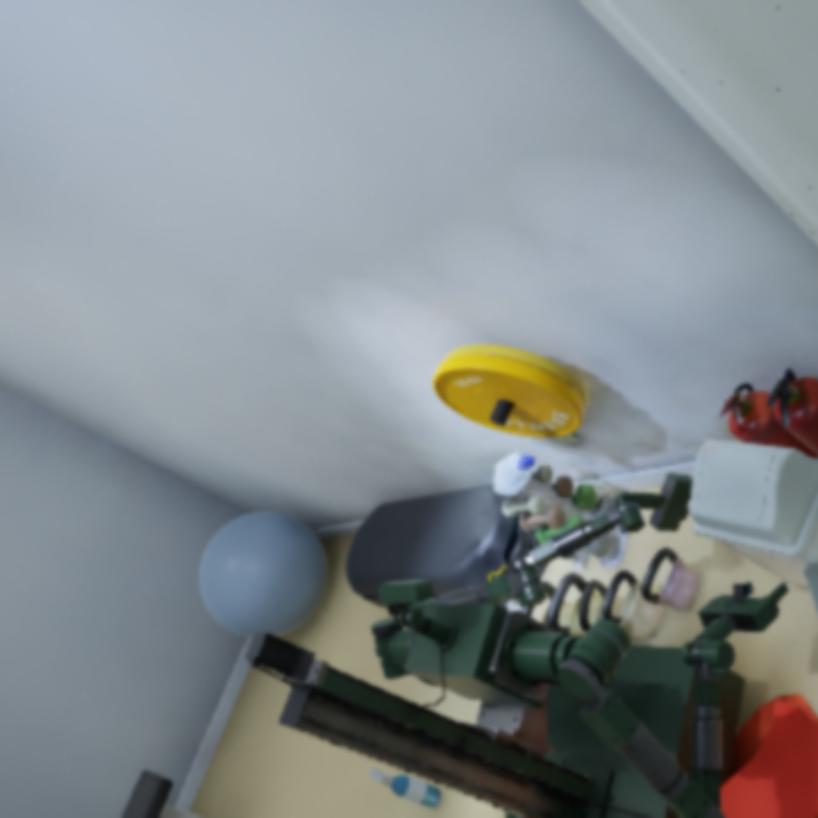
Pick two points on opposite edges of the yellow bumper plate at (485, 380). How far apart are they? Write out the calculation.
Real span ~ 42.2 cm
Opposite edges: (434, 377), (583, 414)
Apparent span = sqrt((583 - 434)**2 + (414 - 377)**2) = 154 px
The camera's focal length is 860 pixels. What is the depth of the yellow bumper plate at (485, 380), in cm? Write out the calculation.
Depth = focal length * real span / apparent span = 860 * 42.2 / 154 = 235.7 cm
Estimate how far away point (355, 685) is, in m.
1.70
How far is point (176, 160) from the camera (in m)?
2.07
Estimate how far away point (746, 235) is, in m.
1.71
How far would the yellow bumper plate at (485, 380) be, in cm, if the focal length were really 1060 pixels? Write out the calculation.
Depth = focal length * real span / apparent span = 1060 * 42.2 / 154 = 290.5 cm
